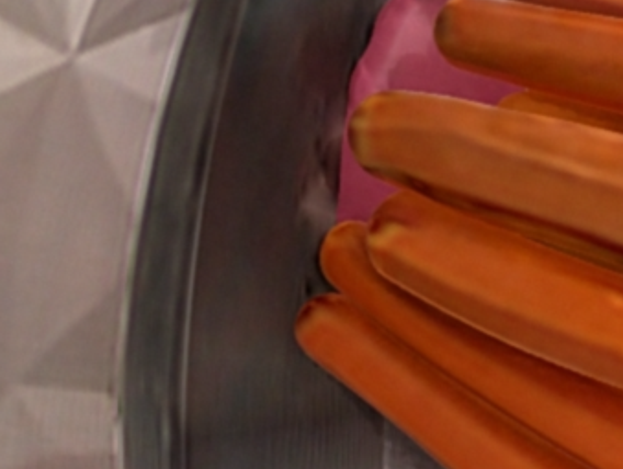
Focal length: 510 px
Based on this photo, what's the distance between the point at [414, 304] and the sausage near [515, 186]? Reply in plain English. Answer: Close to 44 millimeters.
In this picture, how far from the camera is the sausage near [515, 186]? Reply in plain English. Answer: Estimated at 98 millimeters.
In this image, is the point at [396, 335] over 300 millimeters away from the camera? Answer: No
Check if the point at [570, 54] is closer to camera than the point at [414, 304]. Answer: Yes
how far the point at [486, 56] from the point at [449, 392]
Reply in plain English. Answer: Around 88 millimeters, point to point.
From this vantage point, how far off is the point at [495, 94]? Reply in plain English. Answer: 178 millimeters from the camera.
